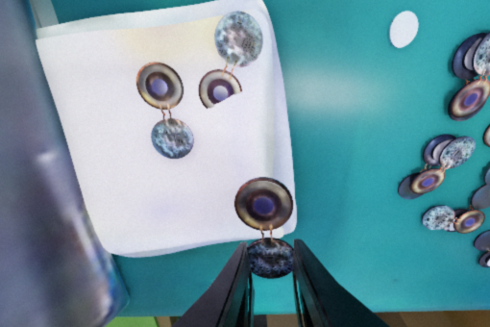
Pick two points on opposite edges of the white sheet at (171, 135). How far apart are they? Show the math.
Actual span ≈ 15.5 cm
Edge pixels: (151, 10), (189, 249)
Apparent span = √((189 − 151)² + (249 − 10)²) = 242 px
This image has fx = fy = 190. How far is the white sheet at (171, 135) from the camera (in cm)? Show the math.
Distance = focal length × actual span ÷ apparent span = 190 × 15.5 ÷ 242 = 12.2 cm
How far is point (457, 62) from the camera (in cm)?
11.4
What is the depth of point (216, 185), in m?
0.130
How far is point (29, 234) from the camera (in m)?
0.102
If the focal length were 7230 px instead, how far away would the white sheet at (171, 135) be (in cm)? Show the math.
Distance = focal length × actual span ÷ apparent span = 7230 × 15.5 ÷ 242 = 463.1 cm
